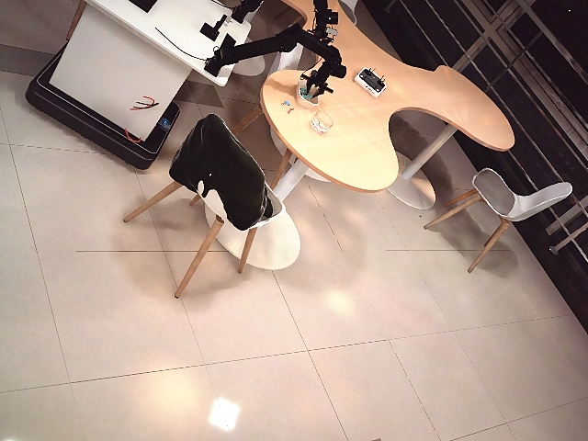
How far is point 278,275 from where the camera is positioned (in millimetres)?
3598

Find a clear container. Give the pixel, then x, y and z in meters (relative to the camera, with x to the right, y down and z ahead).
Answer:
(322, 117), at (0.135, -0.498, 3.249)

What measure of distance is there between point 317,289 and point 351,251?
0.499m

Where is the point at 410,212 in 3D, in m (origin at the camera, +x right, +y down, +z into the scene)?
(0.826, -0.055, 4.793)

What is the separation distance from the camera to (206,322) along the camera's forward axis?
311.6 centimetres

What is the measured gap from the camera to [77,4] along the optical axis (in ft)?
13.586

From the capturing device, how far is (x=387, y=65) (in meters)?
4.209

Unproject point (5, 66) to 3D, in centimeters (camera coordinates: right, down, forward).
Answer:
(-147.3, -78.5, 344.1)

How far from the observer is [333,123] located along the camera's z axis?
131.88 inches

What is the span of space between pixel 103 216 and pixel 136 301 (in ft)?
1.560

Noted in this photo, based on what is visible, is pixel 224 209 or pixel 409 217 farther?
pixel 409 217

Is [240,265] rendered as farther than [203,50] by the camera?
Yes

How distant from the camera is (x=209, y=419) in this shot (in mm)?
2794

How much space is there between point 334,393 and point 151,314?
0.983 metres

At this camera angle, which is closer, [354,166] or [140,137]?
[354,166]

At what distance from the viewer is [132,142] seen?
3397 millimetres

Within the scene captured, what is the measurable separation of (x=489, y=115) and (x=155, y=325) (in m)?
2.855

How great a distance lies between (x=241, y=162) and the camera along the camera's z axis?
261.5 centimetres
